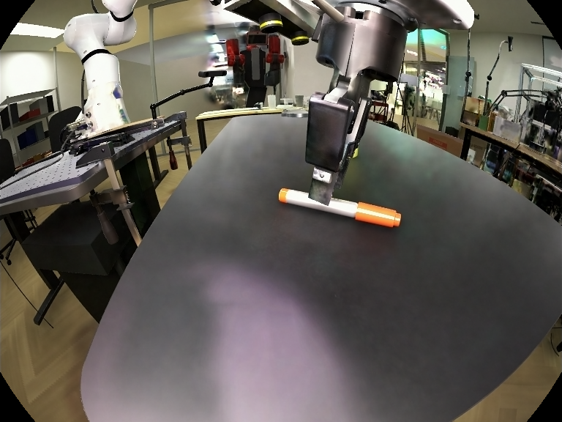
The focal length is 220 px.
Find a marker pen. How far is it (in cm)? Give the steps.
Pixel: (300, 201)
Edges: (278, 194), (356, 210)
Apparent span = sqrt((356 - 278)^2 + (210 - 194)^2) = 80 px
Real span ≈ 9.0 cm
Depth = focal length * real span / apparent span = 220 * 9.0 / 80 = 24.8 cm
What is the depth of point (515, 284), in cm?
12.0
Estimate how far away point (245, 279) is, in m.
0.164
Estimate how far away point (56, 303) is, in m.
0.790
